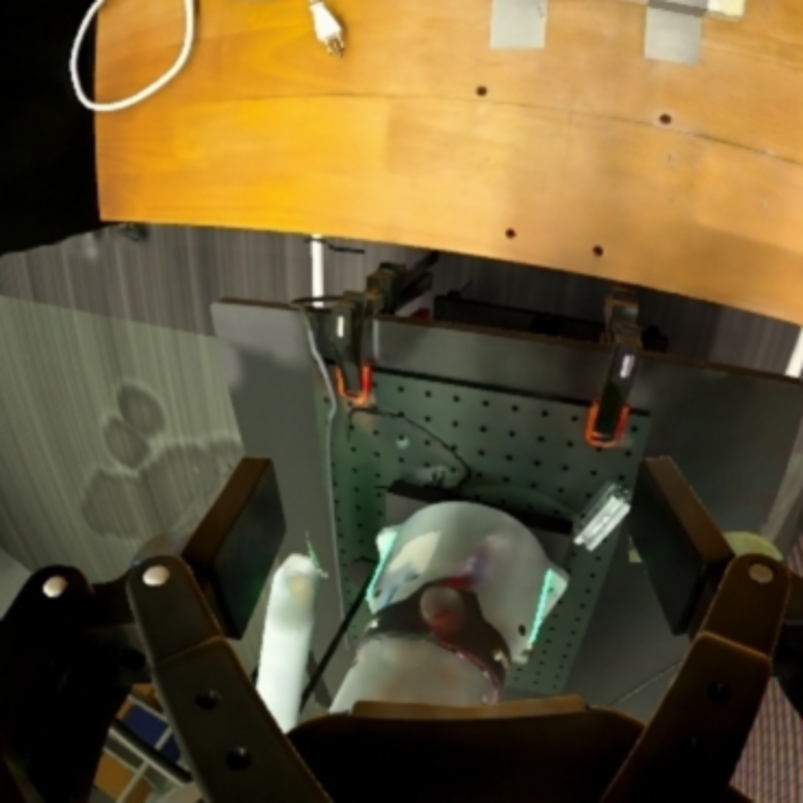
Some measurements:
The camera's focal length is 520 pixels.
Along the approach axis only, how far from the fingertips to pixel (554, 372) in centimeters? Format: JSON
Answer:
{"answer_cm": 28.2}
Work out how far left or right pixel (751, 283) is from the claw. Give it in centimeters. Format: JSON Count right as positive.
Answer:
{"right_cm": 26.9}
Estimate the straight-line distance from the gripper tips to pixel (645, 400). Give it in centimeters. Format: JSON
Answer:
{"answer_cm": 32.3}
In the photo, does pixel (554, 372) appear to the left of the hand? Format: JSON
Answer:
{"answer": false}
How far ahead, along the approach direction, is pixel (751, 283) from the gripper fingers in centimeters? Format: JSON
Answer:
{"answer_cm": 29.8}
